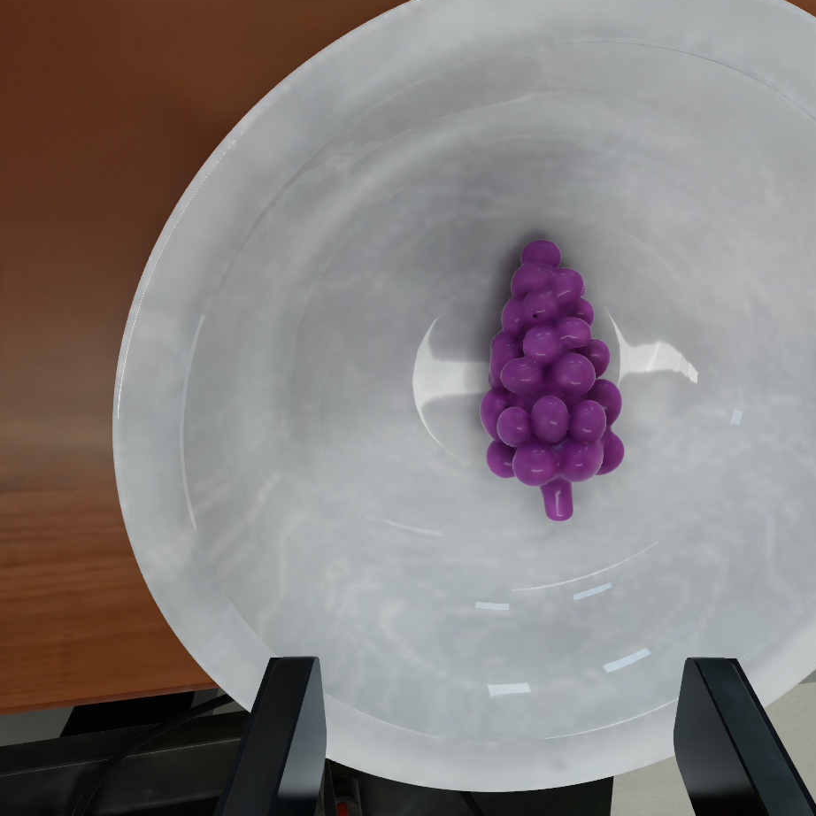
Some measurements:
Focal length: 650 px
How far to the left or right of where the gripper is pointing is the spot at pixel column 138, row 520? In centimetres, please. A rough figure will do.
I'd say 8 centimetres to the left.
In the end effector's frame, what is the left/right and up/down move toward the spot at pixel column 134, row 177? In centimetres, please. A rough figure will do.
It's 10 centimetres to the left and 8 centimetres up in the gripper's frame.
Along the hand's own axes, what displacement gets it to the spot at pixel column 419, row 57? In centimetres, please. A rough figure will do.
The TCP reaches the spot at pixel column 419, row 57 after a tool-frame translation of 1 centimetre to the left, 10 centimetres up and 5 centimetres forward.
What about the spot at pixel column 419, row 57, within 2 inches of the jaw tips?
Nope
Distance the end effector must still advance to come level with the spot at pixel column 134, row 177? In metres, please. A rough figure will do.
0.10 metres along the approach axis.
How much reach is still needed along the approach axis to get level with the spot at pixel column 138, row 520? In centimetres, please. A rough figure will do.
The spot at pixel column 138, row 520 is 3 centimetres ahead.
